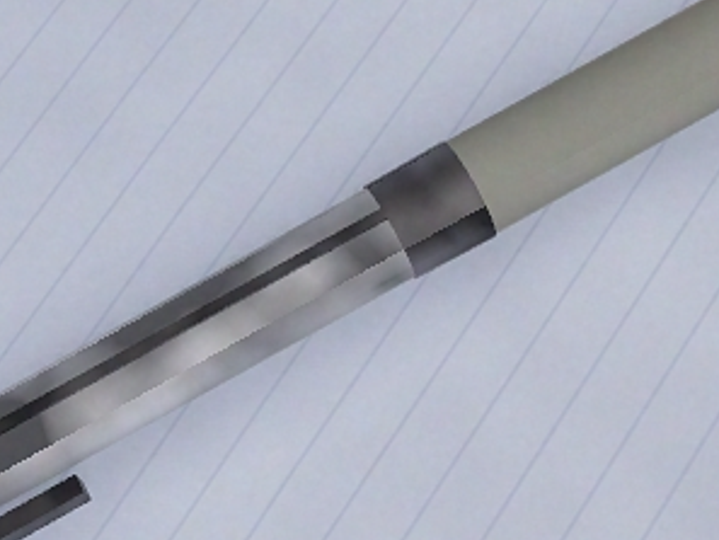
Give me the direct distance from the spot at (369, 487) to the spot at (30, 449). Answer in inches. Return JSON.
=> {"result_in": 1.2}
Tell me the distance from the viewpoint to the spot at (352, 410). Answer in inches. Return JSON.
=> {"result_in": 7.4}
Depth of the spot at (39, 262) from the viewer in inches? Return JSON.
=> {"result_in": 7.7}
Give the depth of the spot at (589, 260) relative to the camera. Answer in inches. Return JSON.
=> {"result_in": 7.5}
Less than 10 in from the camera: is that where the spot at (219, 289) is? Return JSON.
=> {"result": true}
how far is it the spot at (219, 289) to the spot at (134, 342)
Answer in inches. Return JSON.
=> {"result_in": 0.4}
